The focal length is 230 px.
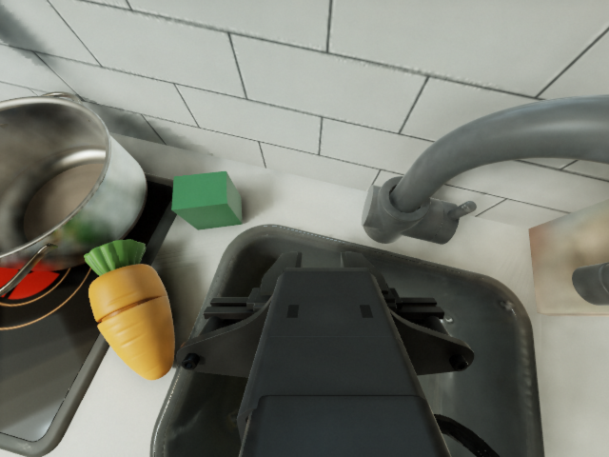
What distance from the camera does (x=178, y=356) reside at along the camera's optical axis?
0.080 m

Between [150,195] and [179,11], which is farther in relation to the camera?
[150,195]

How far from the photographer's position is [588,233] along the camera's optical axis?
0.465 ft

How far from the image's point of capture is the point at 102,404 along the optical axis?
154 mm

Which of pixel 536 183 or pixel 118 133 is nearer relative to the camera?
pixel 536 183

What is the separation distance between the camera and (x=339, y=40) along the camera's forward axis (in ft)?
0.332

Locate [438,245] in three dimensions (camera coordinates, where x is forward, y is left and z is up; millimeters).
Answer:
(186, -115, -15)

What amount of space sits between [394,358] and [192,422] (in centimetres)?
19.3

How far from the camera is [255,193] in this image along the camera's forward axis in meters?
0.207

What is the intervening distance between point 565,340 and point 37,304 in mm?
386

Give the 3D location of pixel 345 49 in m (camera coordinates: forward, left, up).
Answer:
(0.104, -0.020, 0.082)

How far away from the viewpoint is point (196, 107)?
167 mm

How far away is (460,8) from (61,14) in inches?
7.75

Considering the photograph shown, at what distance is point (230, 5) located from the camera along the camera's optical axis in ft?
0.335

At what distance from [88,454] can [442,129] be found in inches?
11.20

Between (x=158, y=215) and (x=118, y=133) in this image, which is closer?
(x=158, y=215)

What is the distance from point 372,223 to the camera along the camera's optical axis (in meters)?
0.161

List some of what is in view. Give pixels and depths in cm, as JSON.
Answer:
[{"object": "tap lever", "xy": [448, 229], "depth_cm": 15.1}, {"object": "green block", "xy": [215, 190], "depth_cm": 16.3}, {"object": "tap spout", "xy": [571, 127], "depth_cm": 6.5}, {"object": "carrot", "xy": [152, 334], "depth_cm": 14.3}]
